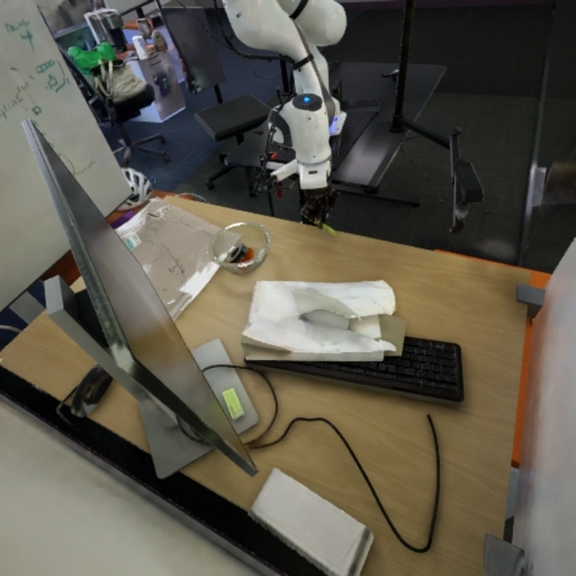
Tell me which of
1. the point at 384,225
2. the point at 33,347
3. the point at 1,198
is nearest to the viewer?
the point at 33,347

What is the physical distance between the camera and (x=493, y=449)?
64.3 cm

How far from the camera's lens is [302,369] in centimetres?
76.3

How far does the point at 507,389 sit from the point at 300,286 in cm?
48.9

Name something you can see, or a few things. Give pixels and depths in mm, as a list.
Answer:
- black computer mouse [86,396]: 790 mm
- clear glass bowl [263,240]: 1023 mm
- small white box [336,541]: 538 mm
- black keyboard [431,358]: 746 mm
- black computer monitor [146,356]: 291 mm

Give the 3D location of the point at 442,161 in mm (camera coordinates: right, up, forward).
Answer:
(1045, 855, 2454)

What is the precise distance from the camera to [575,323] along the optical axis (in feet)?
2.10

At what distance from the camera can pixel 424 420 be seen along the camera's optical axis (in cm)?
69.1

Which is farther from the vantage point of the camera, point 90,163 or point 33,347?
point 90,163

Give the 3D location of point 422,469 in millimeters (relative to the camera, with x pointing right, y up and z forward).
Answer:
(236, -319, 637)

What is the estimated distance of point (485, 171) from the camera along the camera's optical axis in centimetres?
232.0

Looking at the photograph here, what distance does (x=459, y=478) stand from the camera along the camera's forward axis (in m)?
0.62

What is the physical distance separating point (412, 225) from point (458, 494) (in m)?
1.69

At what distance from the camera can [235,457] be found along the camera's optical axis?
1.425ft

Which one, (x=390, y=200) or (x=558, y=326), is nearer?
(x=558, y=326)

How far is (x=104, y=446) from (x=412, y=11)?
1.89 metres

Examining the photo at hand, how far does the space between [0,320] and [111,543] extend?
2351mm

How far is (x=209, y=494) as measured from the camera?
4.294ft
